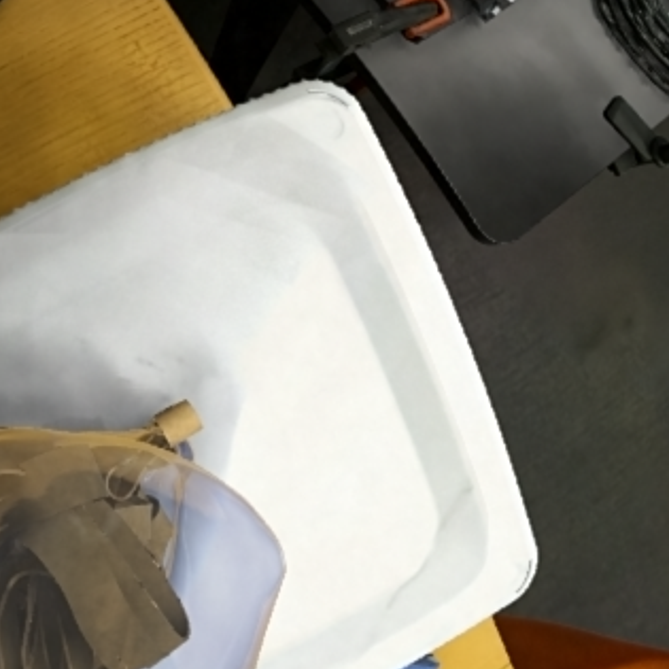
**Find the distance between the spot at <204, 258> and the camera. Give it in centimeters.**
About 26 cm from the camera.

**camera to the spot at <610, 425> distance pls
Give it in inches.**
Maybe 56 in.

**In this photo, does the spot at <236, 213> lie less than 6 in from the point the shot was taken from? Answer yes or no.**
No.

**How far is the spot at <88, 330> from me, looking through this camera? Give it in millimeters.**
I'd say 250 mm.

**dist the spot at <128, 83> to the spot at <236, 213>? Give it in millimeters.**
Close to 195 mm.

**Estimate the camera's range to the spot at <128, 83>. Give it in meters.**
It's roughly 0.40 m from the lens.

